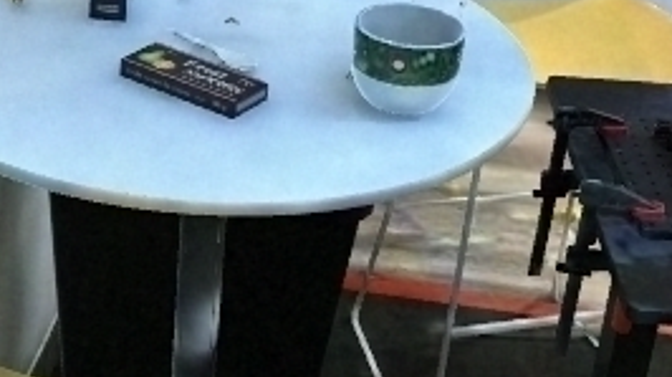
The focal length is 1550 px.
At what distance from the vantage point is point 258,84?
165.8 cm

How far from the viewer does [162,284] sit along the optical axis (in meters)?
2.433

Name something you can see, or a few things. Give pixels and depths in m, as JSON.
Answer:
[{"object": "dark candy pack", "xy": [228, 97], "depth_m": 1.625}]

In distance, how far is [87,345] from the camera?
2512 millimetres

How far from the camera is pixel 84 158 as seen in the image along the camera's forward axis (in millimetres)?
1521

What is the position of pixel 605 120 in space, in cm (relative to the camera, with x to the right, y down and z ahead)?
(35.2, -8.9, 203.2)

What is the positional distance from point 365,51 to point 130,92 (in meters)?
0.255

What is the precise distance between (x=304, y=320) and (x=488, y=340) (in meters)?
0.832

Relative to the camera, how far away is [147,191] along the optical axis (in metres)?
1.477

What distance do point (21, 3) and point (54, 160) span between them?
1.227 feet

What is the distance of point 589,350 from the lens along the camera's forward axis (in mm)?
3197

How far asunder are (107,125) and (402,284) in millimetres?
1817

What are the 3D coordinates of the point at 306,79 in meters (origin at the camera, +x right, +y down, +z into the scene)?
(-0.033, -0.121, 1.729)

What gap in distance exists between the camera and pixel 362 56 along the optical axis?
1.646 metres

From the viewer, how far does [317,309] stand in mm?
2439
